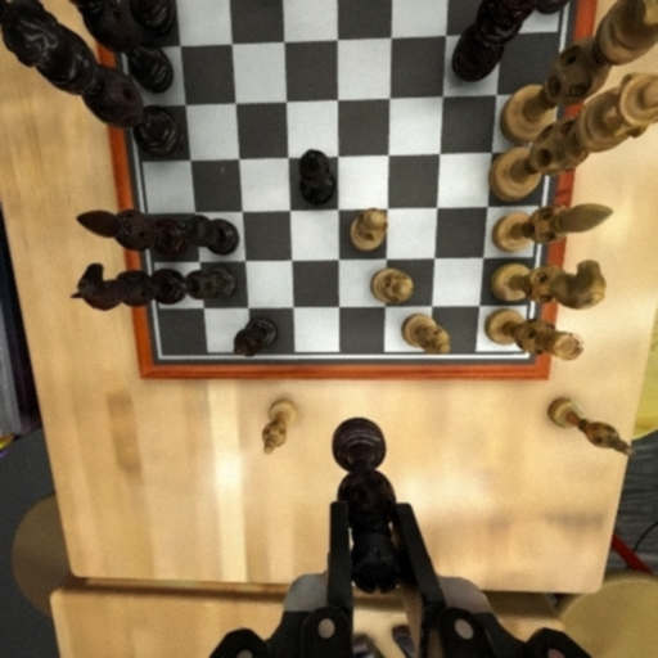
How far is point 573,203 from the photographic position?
0.251 meters

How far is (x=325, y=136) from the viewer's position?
23.0 cm

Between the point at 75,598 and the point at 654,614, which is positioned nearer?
the point at 75,598

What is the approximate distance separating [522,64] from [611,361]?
26.1 cm

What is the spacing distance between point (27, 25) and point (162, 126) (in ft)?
0.313

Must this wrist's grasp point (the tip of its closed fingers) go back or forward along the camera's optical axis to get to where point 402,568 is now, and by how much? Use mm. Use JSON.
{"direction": "back", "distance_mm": 20}

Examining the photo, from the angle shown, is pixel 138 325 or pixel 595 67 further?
pixel 138 325

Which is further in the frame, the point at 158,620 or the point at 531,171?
the point at 158,620

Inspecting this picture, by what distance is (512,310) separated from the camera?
0.239 m

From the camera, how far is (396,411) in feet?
0.954

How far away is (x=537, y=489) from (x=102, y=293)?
41.1cm

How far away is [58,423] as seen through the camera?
305mm

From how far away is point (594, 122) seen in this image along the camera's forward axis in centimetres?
14.6

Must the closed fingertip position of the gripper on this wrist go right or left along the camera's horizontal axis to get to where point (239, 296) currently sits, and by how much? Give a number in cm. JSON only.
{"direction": "left", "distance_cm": 9.3}

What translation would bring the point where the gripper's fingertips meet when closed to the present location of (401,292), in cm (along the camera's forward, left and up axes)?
(6.6, -2.9, 10.0)

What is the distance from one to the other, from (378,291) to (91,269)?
0.189 meters

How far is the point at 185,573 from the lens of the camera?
334 millimetres

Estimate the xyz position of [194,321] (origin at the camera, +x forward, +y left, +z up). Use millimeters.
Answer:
(260, 118, 6)

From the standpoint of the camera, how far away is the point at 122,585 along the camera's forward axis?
35.3cm

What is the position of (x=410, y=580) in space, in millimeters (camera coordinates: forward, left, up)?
(90, -25, -76)

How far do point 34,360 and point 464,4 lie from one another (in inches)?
18.77

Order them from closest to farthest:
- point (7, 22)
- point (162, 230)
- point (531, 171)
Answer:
point (7, 22)
point (531, 171)
point (162, 230)

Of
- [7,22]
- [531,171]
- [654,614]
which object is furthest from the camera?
[654,614]

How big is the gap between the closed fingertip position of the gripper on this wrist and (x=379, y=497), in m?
0.010

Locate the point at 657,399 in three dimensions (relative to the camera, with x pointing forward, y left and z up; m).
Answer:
(0.600, -0.667, -0.142)

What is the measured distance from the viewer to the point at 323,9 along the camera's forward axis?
214 mm

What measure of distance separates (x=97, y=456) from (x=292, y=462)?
0.206m
